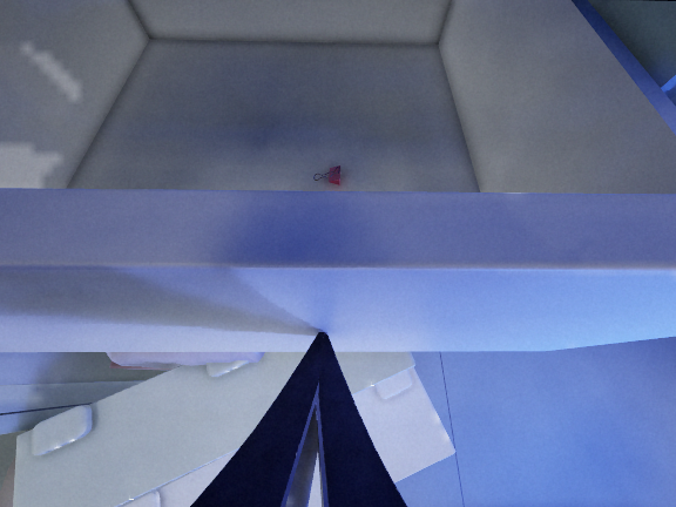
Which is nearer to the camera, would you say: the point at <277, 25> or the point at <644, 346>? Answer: the point at <277, 25>
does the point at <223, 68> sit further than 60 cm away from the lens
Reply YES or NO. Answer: NO
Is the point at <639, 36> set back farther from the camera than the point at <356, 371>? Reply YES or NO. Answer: NO
